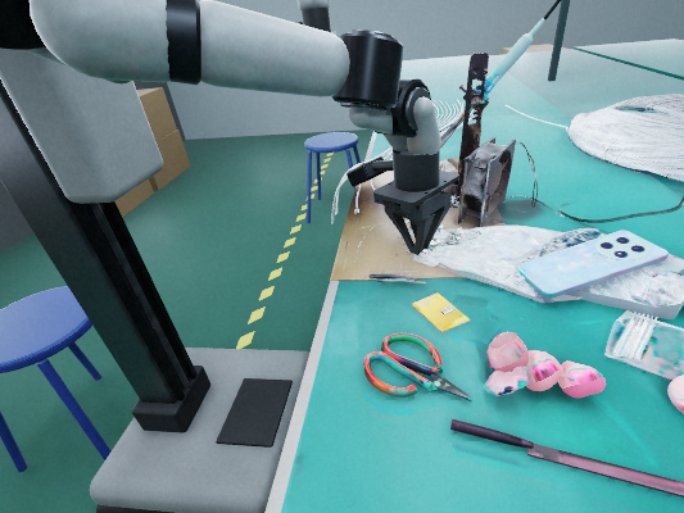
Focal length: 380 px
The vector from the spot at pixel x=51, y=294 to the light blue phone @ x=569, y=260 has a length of 1344 millimetres.
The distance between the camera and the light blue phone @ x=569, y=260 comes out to 477 millimetres.
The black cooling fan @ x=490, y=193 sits 619 millimetres from the camera.
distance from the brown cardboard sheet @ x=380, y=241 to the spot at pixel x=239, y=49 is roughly 378 millimetres
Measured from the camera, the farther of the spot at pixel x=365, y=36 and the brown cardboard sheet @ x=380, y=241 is the brown cardboard sheet @ x=380, y=241.
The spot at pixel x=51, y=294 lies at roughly 1160 millimetres from the camera.
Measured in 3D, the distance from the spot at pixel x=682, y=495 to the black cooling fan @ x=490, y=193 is 451 millimetres.
